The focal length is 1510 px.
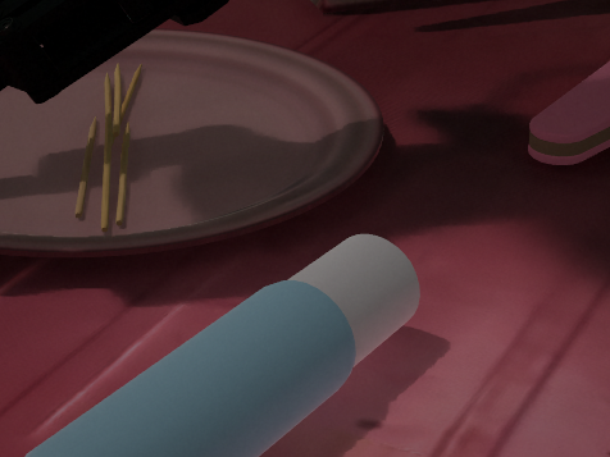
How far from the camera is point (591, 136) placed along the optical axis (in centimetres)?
42.1

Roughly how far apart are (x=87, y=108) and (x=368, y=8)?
13.0cm

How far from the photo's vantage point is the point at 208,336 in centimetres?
29.1

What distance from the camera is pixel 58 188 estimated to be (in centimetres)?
40.2

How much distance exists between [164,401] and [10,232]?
0.118 metres

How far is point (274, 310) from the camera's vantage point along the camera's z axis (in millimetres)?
299

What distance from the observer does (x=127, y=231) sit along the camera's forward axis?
0.380 m

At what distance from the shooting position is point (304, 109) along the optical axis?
447 millimetres

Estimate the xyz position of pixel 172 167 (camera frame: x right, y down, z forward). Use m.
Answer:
(-0.036, -0.017, 0.414)

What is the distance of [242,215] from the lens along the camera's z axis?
37.4 centimetres

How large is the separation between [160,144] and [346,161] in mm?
58

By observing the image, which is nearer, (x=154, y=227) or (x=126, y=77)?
(x=154, y=227)

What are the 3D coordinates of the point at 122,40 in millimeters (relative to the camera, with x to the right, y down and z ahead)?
(-41, -42, 338)

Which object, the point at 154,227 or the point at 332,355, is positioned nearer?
the point at 332,355

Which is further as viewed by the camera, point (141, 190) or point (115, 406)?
point (141, 190)

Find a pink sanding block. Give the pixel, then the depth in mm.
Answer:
(564, 128), 418 mm

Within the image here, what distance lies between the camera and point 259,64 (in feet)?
1.547

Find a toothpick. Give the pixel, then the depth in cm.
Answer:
(118, 209), 38.6 cm

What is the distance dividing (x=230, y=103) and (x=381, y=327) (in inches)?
6.05
